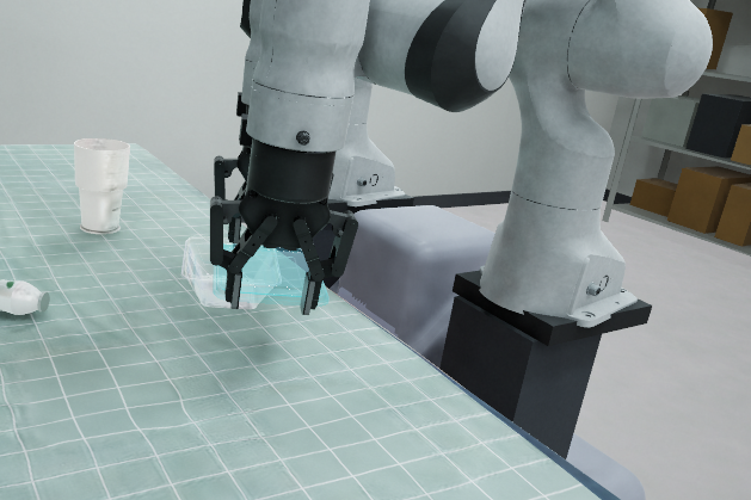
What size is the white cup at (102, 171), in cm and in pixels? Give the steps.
Real span ≈ 14.4 cm
Endpoints: (102, 138), (102, 233)
Apparent span = 233 − 138 = 95 px
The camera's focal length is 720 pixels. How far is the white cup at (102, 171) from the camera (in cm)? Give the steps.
Depth = focal length × real span ÷ apparent span = 720 × 14.4 ÷ 95 = 109.1 cm
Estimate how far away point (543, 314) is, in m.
0.897
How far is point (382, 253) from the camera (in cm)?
115.6
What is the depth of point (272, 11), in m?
0.568
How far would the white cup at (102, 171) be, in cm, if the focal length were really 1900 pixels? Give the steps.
Depth = focal length × real span ÷ apparent span = 1900 × 14.4 ÷ 95 = 288.0 cm
